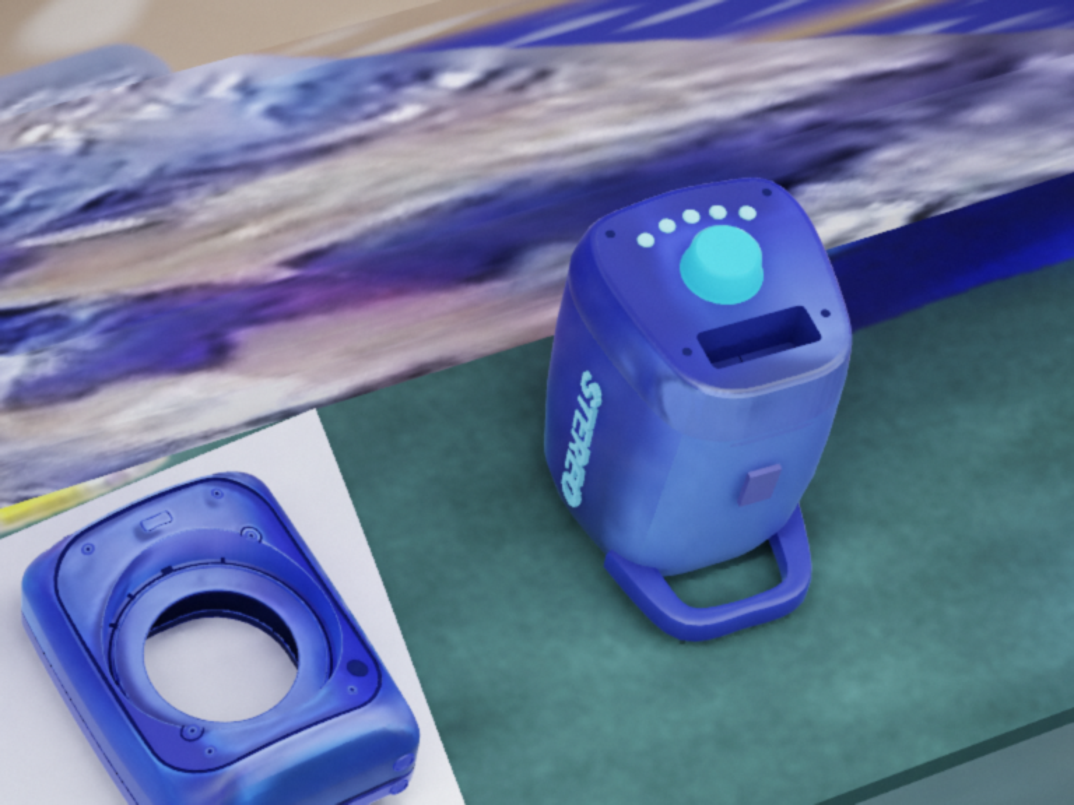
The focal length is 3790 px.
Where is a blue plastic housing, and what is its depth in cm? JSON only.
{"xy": [178, 534], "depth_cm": 233.2}
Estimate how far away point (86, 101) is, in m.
2.201
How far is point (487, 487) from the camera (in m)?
2.494
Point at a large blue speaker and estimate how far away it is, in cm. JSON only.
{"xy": [662, 467], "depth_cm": 233.8}
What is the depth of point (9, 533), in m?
2.429
